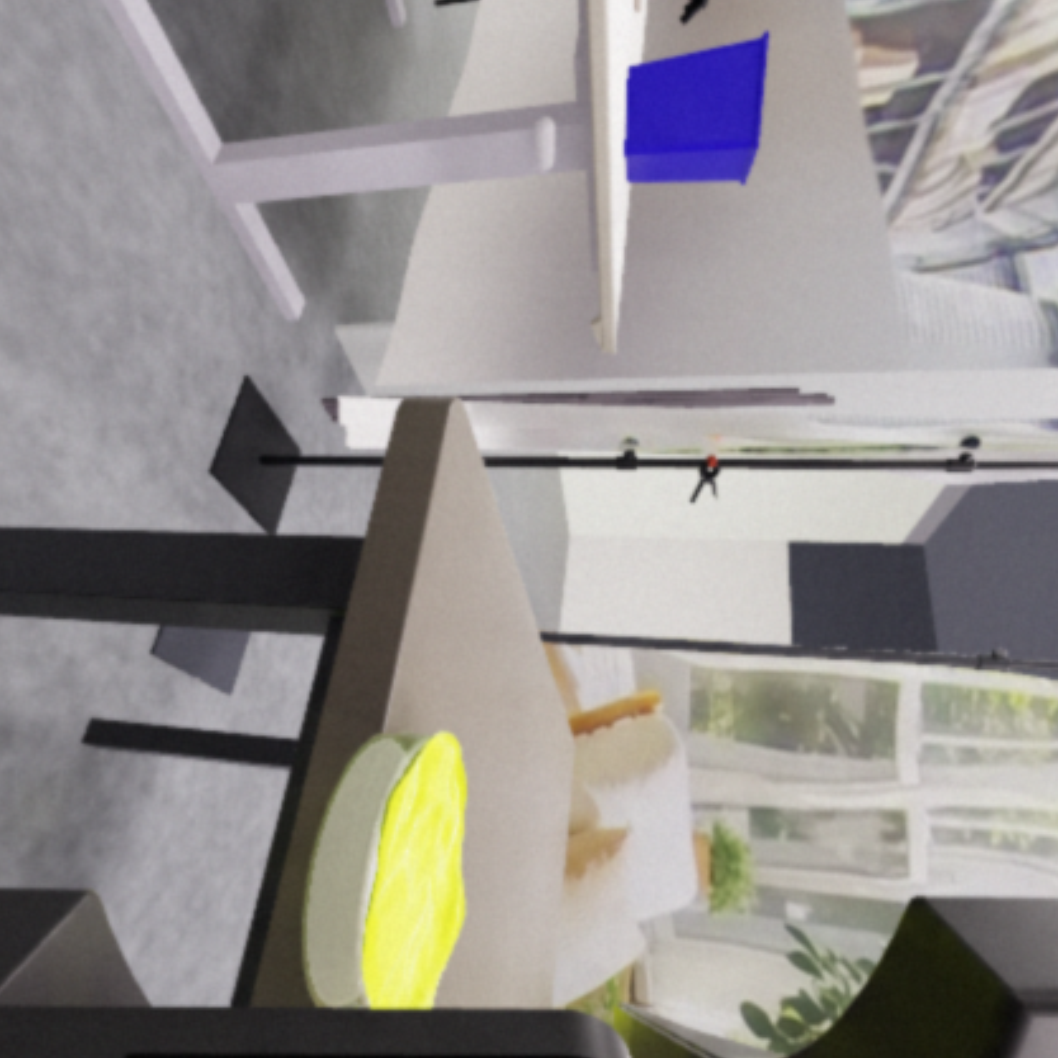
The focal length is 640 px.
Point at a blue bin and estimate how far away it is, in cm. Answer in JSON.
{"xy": [688, 143], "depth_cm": 120.3}
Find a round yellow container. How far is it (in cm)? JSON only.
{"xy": [374, 843], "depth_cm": 17.2}
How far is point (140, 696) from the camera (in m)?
1.081
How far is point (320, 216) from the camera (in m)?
1.563
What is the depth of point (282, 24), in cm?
136.8
